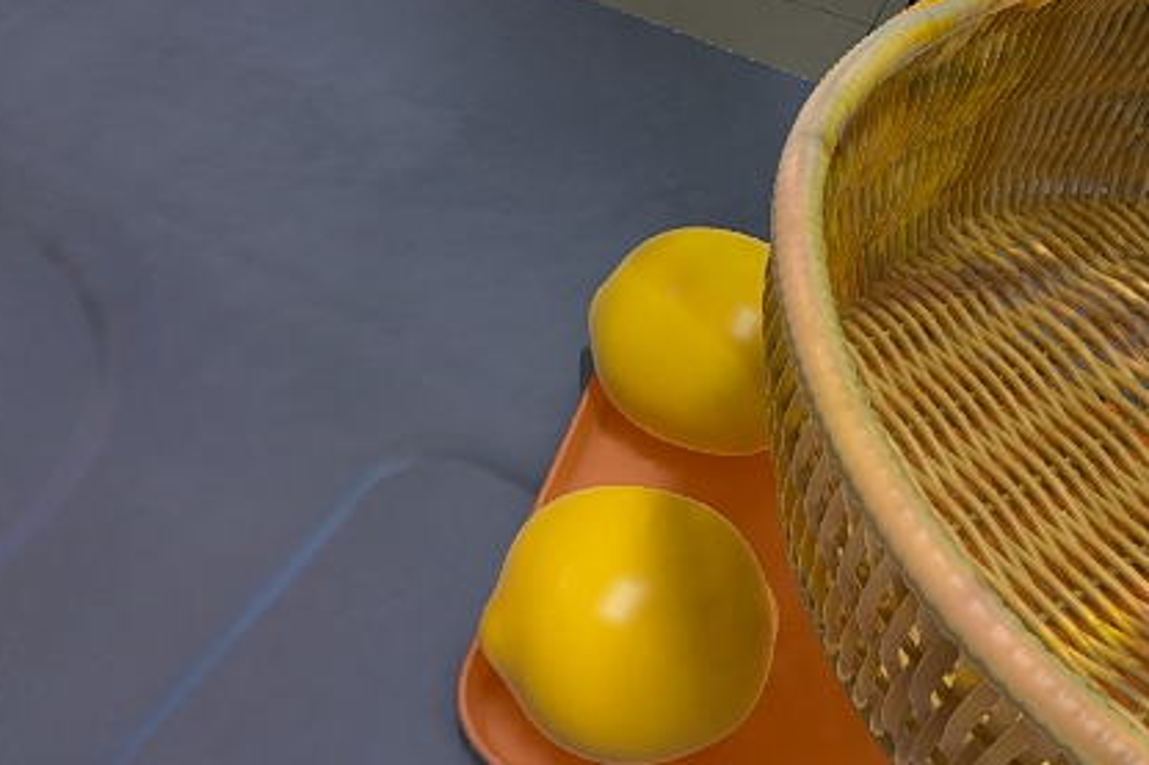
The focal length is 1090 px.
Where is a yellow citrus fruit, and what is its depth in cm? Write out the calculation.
Location: (678, 617)
Endpoints: (500, 573), (767, 680)
Apparent span = sqrt((767 - 500)**2 + (680 - 573)**2) = 288 px
Actual span ~ 7.7 cm
Distance from the camera = focal length * actual span / apparent span = 1090 * 7.7 / 288 = 29.1 cm
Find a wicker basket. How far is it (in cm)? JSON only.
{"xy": [1001, 53], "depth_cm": 24.6}
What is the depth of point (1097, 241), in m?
0.293
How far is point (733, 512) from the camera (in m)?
0.384
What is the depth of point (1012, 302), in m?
0.277
